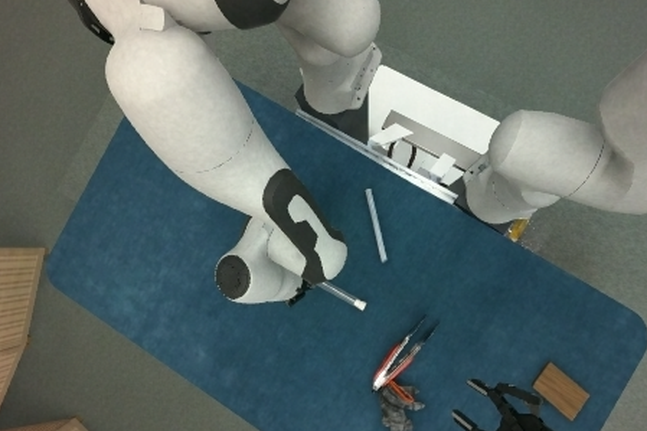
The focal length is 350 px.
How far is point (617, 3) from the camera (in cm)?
154.8
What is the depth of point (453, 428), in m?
0.843
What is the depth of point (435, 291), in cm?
85.9
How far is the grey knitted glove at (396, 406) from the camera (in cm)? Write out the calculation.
Real size ≈ 11.3 cm
Opposite edges: (387, 426), (408, 385)
Size in pixels = √((408 − 387)² + (426 − 385)²) = 46 px
Depth = focal length × real size / size in pixels = 350 × 11.3 / 46 = 86.0 cm
